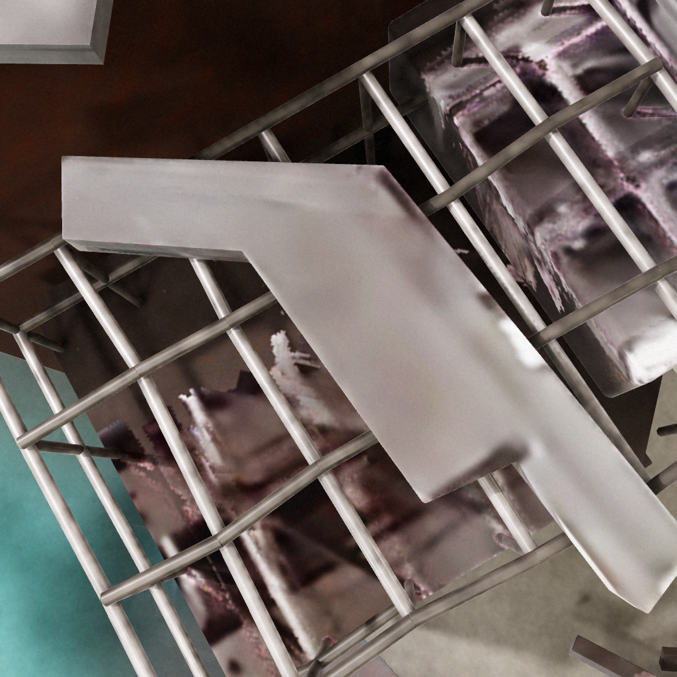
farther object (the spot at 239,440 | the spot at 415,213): the spot at 239,440
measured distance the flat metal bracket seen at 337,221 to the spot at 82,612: 82 centimetres
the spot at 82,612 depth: 102 centimetres
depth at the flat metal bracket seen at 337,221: 41 centimetres
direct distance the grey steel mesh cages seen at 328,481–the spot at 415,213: 15 centimetres
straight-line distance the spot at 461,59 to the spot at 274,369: 25 centimetres
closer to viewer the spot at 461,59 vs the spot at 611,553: the spot at 611,553
